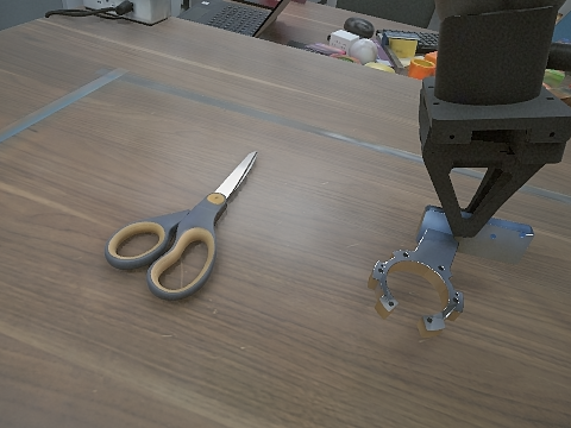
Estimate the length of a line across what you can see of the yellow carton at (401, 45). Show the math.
True size ≈ 9.5 cm
Edge pixels: (380, 44), (417, 47)
Size in the image = √((417 − 380)² + (47 − 44)²) = 37 px
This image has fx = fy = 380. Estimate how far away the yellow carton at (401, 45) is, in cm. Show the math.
Depth = focal length × true size ÷ size in the image = 380 × 9.5 ÷ 37 = 97.6 cm
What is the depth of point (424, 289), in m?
0.32
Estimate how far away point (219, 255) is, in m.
0.31
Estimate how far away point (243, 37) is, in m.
0.70
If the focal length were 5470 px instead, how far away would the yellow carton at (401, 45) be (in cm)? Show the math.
Depth = focal length × true size ÷ size in the image = 5470 × 9.5 ÷ 37 = 1404.5 cm
